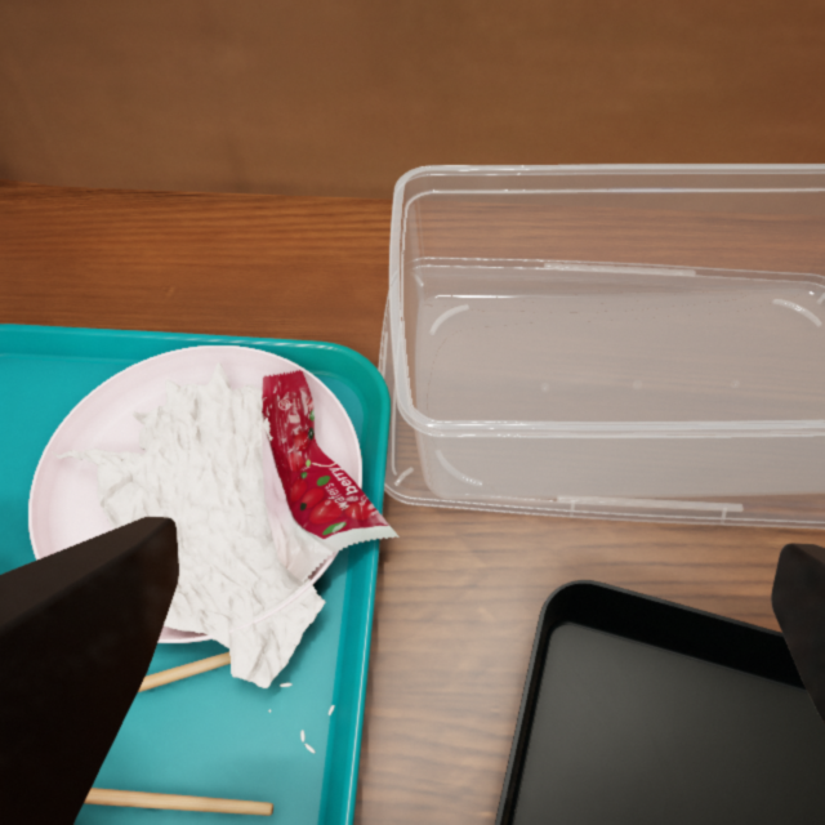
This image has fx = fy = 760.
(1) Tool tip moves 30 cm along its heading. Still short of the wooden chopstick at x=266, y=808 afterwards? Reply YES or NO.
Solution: NO
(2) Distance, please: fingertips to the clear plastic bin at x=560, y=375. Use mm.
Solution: The fingertips are 394 mm from the clear plastic bin at x=560, y=375.
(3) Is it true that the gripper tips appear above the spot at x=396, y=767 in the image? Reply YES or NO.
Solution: YES.
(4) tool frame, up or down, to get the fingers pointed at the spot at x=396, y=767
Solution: In the gripper frame, pointing straight at the spot at x=396, y=767 requires the gripper to move down.
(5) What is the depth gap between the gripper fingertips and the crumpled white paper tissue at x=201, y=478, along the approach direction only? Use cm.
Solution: 29.3 cm or so.
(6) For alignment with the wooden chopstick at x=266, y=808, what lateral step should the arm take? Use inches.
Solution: Best guess: 3.2 in left.
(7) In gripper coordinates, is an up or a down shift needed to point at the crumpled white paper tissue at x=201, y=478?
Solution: In gripper coordinates, the vertical direction toward the crumpled white paper tissue at x=201, y=478 is down.
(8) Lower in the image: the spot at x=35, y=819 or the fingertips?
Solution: The spot at x=35, y=819 is lower in the image.
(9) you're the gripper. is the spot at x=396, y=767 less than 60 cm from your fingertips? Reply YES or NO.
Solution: YES
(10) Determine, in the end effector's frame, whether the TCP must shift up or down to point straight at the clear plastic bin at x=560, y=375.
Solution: For pointing at the clear plastic bin at x=560, y=375, the required vertical shift in the gripper's own frame is down.
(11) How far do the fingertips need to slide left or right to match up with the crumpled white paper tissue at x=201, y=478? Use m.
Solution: Close to 0.131 m left.
